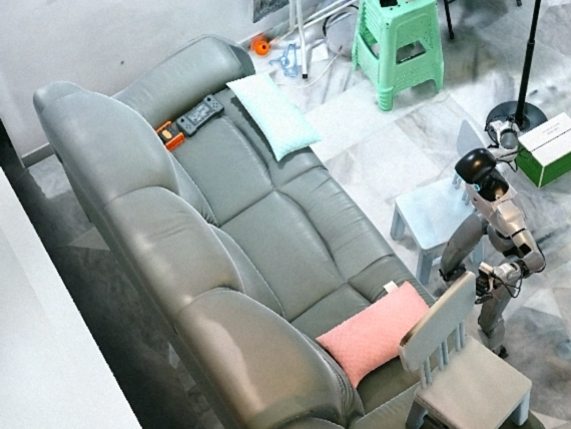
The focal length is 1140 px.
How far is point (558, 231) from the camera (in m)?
5.228
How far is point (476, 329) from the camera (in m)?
4.978
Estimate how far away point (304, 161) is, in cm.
494.6
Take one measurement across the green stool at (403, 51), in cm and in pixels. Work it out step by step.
Actual size: about 46.2 cm
Opposite edges: (351, 51), (441, 51)
Size in pixels = 441 - 351 = 90 px
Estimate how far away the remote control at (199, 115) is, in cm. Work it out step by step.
Actual size: about 20.9 cm
Opposite edges: (182, 130), (218, 101)
Size in pixels = sqrt((218 - 182)^2 + (130 - 101)^2) = 46 px
Distance from the camera = focal length * actual size / size in pixels = 1140 * 20.9 / 46 = 518.0 cm
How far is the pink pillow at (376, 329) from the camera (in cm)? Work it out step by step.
Actual size: about 42.6 cm
Opposite edges: (337, 361), (420, 296)
Size in pixels = sqrt((420 - 337)^2 + (361 - 296)^2) = 105 px
Distance from the camera = focal length * actual size / size in pixels = 1140 * 42.6 / 105 = 462.5 cm
